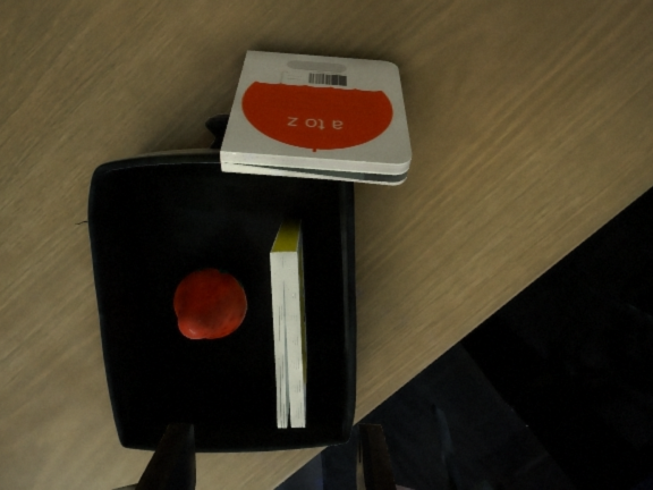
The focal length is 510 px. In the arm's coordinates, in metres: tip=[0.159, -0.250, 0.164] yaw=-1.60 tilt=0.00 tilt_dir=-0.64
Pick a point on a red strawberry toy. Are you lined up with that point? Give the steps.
Red strawberry toy: at (211, 313)
Going straight down, the gripper lands at: (287, 348)
Gap right in the picture ≈ -0.045 m
Gap up in the picture ≈ -0.003 m
Picture right, in the arm's axes = (cos(yaw), sin(yaw)) = (cos(-1.60), sin(-1.60)) = (-0.029, -1.000)
Picture up, in the arm's axes = (-sin(yaw), cos(yaw)) = (1.000, -0.029)
Move = gap right · picture right + gap up · picture up = -0.045 · (-0.029, -1.000) + (-0.003) · (1.000, -0.029) = (-0.002, 0.045) m
Target = tip + move = (0.159, -0.250) + (-0.002, 0.045) = (0.157, -0.205) m
Length of the move = √((-0.002)² + 0.045²) = 0.045 m
Lined up (within 0.02 m)? 0.045 ≥ 0.02, so no
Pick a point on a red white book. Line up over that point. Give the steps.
Red white book: at (295, 133)
Going straight down, the gripper lands at: (287, 348)
Gap right in the picture ≈ 0.003 m
Gap up in the picture ≈ 0.097 m
Picture right, in the arm's axes = (cos(yaw), sin(yaw)) = (cos(-1.60), sin(-1.60)) = (-0.029, -1.000)
Picture up, in the arm's axes = (-sin(yaw), cos(yaw)) = (1.000, -0.029)
Move = gap right · picture right + gap up · picture up = 0.003 · (-0.029, -1.000) + 0.097 · (1.000, -0.029) = (0.097, -0.006) m
Target = tip + move = (0.159, -0.250) + (0.097, -0.006) = (0.256, -0.256) m
Length of the move = √(0.097² + (-0.006)²) = 0.097 m
Already lined up (within 0.02 m)? 0.097 ≥ 0.02, so no
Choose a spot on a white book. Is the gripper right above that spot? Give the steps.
White book: at (293, 271)
Going straight down, the gripper lands at: (287, 348)
Gap right in the picture ≈ 0.003 m
Gap up in the picture ≈ 0.036 m
Picture right, in the arm's axes = (cos(yaw), sin(yaw)) = (cos(-1.60), sin(-1.60)) = (-0.029, -1.000)
Picture up, in the arm's axes = (-sin(yaw), cos(yaw)) = (1.000, -0.029)
Move = gap right · picture right + gap up · picture up = 0.003 · (-0.029, -1.000) + 0.036 · (1.000, -0.029) = (0.036, -0.004) m
Target = tip + move = (0.159, -0.250) + (0.036, -0.004) = (0.195, -0.254) m
Length of the move = √(0.036² + (-0.004)²) = 0.036 m
Lined up (within 0.02 m)? 0.036 ≥ 0.02, so no
